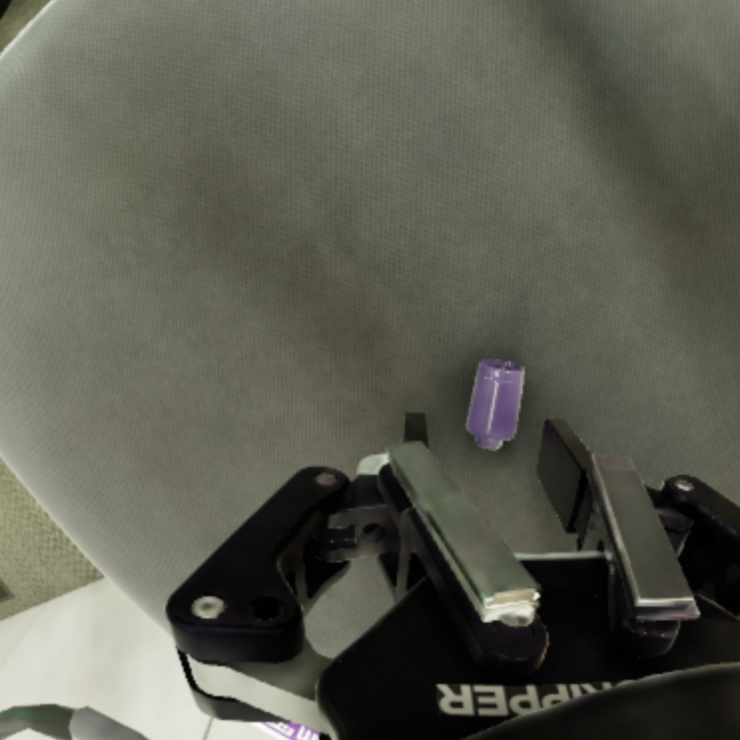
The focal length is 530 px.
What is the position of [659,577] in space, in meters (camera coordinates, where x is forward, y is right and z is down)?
(0.072, 0.047, 0.033)

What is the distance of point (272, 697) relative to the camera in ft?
0.241

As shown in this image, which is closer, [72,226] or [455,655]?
[455,655]

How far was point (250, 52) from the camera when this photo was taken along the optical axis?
0.492 ft

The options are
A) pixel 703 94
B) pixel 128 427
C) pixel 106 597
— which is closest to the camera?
pixel 703 94

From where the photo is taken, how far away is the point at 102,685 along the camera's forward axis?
28.95 inches

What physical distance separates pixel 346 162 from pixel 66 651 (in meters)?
1.224

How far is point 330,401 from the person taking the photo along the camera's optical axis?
19.2 cm

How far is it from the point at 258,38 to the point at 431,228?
0.088m

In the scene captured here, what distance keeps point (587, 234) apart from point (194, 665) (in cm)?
17.1

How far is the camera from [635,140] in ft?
0.514

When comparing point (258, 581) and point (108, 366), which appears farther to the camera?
point (108, 366)

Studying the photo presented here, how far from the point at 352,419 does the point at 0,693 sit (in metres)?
1.333

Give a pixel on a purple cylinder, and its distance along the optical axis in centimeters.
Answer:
(495, 383), 17.1 centimeters

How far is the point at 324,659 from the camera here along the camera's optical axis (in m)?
0.079

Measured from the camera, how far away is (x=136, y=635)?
2.788 ft

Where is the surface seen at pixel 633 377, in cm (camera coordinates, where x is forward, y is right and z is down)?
(18.3, 10.0, 0.2)

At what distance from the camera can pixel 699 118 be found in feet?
0.497
